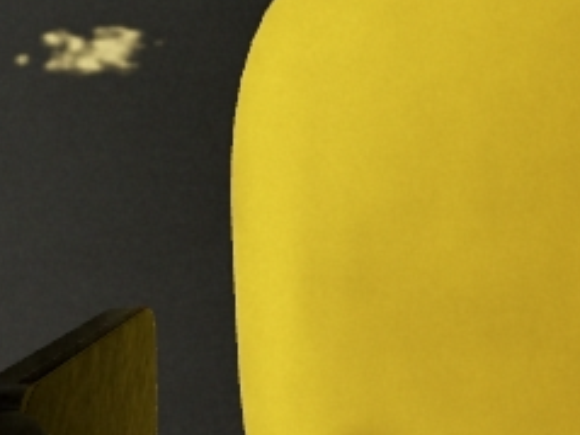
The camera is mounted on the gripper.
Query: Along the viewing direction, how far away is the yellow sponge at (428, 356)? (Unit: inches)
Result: roughly 5.9 in
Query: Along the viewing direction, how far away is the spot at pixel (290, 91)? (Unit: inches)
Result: roughly 6.1 in
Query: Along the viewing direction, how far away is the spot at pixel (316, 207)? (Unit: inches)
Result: roughly 6.0 in
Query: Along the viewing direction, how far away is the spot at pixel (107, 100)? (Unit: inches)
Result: roughly 9.3 in
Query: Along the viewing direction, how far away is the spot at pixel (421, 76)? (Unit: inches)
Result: roughly 5.9 in
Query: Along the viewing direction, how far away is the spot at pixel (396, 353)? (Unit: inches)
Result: roughly 5.9 in
